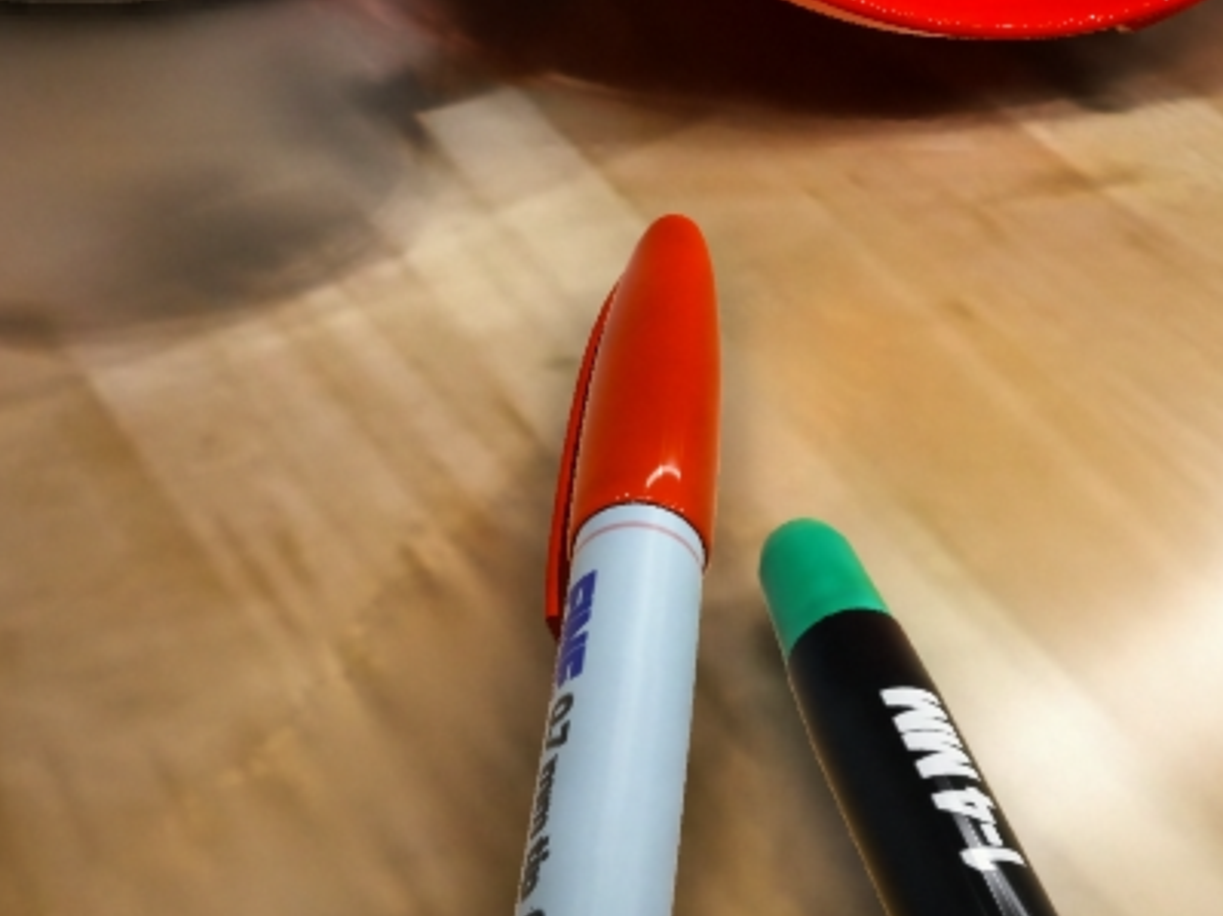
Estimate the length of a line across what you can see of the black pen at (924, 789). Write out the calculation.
Real size ≈ 1.0 cm
Opposite edges: (849, 829), (977, 762)
Size in the image = √((977 - 849)² + (829 - 762)²) = 144 px
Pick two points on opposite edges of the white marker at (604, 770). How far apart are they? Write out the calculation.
Real size ≈ 1.0 cm
Opposite edges: (539, 763), (686, 779)
Size in the image = √((686 - 539)² + (779 - 763)²) = 148 px
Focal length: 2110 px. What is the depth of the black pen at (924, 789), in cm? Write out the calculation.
Depth = focal length × real size / size in the image = 2110 × 1.0 / 144 = 14.7 cm
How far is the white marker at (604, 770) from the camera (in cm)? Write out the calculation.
Depth = focal length × real size / size in the image = 2110 × 1.0 / 148 = 14.3 cm
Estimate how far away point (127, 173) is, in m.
0.23
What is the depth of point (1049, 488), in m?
0.20
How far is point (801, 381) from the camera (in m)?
0.21
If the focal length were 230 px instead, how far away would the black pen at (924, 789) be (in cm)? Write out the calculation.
Depth = focal length × real size / size in the image = 230 × 1.0 / 144 = 1.6 cm
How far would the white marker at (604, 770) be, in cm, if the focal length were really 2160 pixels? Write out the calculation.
Depth = focal length × real size / size in the image = 2160 × 1.0 / 148 = 14.6 cm
